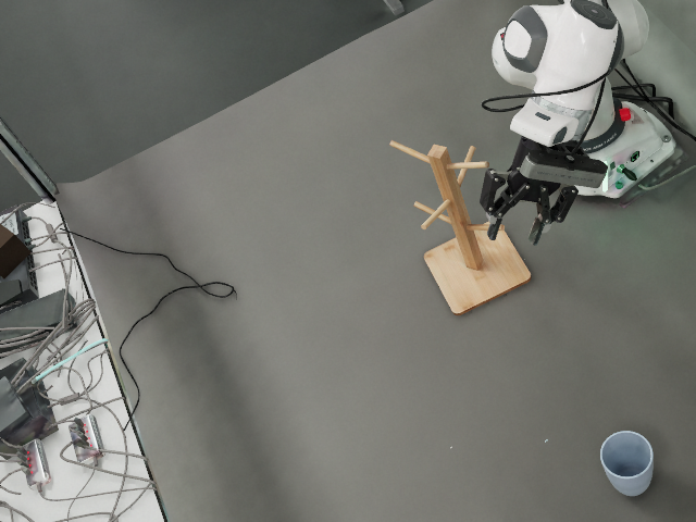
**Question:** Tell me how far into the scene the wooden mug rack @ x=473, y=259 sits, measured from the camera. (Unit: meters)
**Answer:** The camera is 1.98 m from the wooden mug rack @ x=473, y=259.

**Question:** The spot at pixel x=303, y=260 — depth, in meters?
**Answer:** 2.15 m.

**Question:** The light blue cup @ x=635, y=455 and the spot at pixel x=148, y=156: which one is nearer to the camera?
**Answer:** The light blue cup @ x=635, y=455 is closer.

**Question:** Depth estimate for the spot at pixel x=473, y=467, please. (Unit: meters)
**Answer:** About 1.80 m from the camera.

